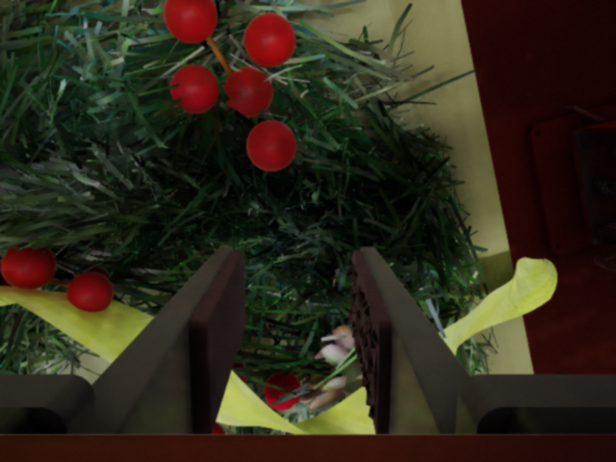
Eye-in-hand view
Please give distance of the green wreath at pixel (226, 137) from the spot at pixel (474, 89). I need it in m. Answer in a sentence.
A straight line from the green wreath at pixel (226, 137) to the spot at pixel (474, 89) would be 0.106 metres long.
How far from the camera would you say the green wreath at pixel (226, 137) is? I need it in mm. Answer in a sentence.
From the viewpoint of this photo, the green wreath at pixel (226, 137) is 210 millimetres away.
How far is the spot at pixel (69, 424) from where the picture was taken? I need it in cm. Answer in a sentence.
The spot at pixel (69, 424) lies at roughly 4.6 centimetres from the camera.
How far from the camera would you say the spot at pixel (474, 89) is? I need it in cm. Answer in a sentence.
Seen from the camera, the spot at pixel (474, 89) lies at a depth of 24.1 centimetres.
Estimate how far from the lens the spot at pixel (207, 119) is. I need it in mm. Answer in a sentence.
The camera is separated from the spot at pixel (207, 119) by 178 millimetres.
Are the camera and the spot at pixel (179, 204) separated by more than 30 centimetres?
no
